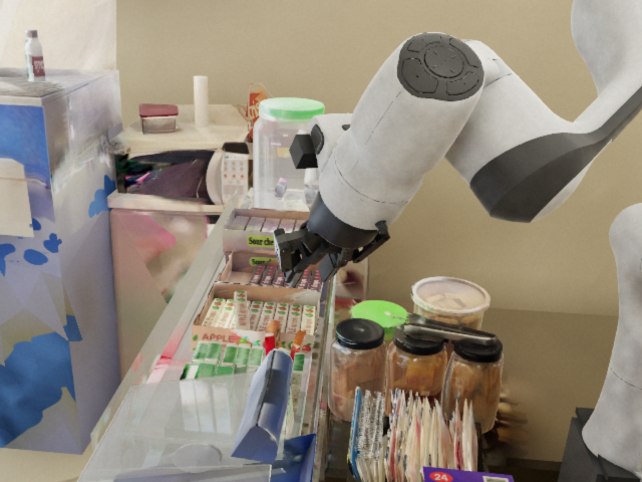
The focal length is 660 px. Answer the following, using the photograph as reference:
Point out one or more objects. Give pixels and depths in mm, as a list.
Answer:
- white candy box [241,305]: 876 mm
- tabbed paper cards [399,473]: 1114 mm

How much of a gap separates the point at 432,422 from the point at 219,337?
0.557 m

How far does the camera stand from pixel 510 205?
57.6 cm

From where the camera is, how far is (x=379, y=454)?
3.725ft

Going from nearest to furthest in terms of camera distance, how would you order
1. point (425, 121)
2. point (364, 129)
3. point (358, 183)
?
point (425, 121) < point (364, 129) < point (358, 183)

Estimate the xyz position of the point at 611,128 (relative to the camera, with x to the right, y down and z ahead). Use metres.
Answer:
(0.258, -0.100, 0.599)

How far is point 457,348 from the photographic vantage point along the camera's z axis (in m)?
1.290

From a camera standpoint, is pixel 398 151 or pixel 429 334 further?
pixel 429 334

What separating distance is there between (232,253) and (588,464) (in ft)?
2.168

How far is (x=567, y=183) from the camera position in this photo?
0.565 m

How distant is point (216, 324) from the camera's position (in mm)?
860

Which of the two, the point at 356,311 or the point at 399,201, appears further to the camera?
the point at 356,311

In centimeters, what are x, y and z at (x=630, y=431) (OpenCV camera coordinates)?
(46.9, 28.8, 102.1)

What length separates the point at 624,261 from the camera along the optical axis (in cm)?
100.6

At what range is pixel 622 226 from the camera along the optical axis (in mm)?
1019

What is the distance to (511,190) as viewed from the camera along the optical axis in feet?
1.853

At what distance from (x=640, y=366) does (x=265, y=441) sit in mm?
712

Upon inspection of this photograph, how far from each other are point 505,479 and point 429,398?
0.923 ft
